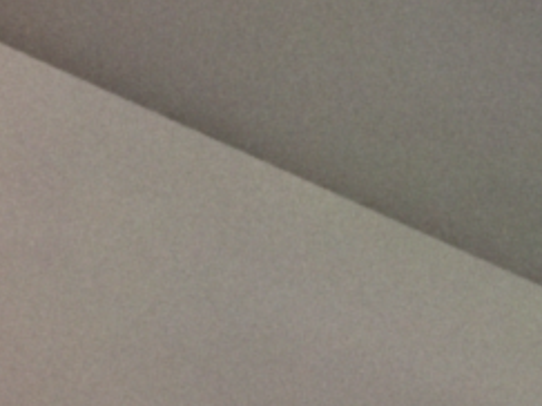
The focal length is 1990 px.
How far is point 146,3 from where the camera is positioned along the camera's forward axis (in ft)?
1.210

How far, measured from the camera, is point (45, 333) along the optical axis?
0.350 metres

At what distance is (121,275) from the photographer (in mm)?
361

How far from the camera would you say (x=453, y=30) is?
34.7 centimetres

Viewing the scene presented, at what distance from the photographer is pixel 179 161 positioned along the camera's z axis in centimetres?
38.1

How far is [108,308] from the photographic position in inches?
14.02

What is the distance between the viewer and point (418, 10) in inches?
13.66

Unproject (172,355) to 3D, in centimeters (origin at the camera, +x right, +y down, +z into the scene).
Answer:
(-1.7, 2.7, 35.3)

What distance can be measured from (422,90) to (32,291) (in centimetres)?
7.9

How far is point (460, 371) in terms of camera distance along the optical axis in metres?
0.366

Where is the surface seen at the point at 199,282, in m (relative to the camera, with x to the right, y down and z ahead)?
(-0.013, 0.014, 0.365)

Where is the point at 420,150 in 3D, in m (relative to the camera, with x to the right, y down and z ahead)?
(0.028, -0.010, 0.371)

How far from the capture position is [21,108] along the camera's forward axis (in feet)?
1.247
